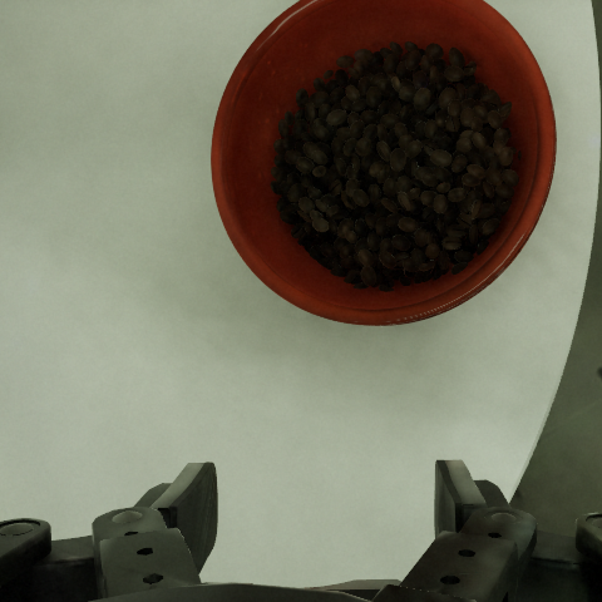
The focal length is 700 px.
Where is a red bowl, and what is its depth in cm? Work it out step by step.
Position in the image: (251, 117)
Opposite edges: (210, 163), (553, 163)
Span in the image = 553 - 210 = 343 px
True span: about 16.4 cm
Distance from the camera = focal length * true span / span in the image = 700 * 16.4 / 343 = 33.5 cm
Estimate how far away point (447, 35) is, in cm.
34.5
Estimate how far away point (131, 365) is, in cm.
43.6
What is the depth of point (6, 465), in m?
0.459
